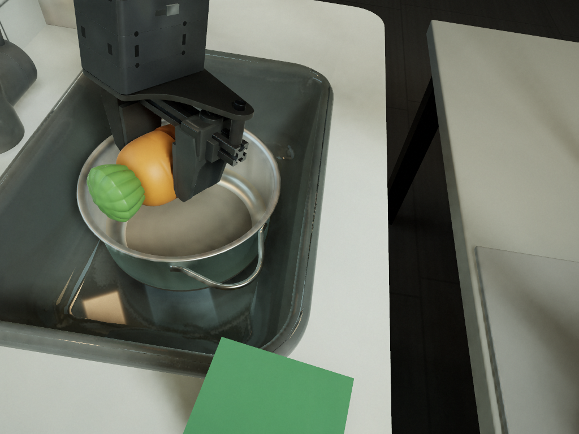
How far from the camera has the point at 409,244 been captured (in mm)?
931

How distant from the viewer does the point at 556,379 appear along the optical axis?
0.320 m

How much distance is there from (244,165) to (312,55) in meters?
0.111

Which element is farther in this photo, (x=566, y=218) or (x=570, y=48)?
(x=570, y=48)

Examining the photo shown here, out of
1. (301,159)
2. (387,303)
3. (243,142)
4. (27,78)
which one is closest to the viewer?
(243,142)

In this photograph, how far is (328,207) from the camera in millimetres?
250

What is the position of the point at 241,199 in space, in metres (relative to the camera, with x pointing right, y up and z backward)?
(-0.036, 0.014, -0.324)

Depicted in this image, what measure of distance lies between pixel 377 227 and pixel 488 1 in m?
1.851

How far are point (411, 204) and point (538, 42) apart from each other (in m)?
0.437

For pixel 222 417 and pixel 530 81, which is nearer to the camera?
pixel 222 417

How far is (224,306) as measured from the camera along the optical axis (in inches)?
10.65

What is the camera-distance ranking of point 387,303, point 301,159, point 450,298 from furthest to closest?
point 450,298, point 301,159, point 387,303

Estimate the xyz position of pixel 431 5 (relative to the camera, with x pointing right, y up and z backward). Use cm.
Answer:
(54.4, 80.8, -163.2)

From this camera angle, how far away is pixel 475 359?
1.129 feet

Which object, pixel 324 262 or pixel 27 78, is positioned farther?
pixel 27 78

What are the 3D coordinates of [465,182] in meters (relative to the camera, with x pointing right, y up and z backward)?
(0.184, 0.036, -0.447)

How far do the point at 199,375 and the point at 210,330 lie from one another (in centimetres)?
7.8

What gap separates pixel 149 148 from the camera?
0.215 m

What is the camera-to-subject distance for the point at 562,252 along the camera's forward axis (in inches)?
15.86

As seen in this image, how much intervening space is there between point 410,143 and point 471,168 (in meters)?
0.319

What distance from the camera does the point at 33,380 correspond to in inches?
7.02

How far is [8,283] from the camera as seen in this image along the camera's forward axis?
233mm

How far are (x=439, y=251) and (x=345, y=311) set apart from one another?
30.58 inches
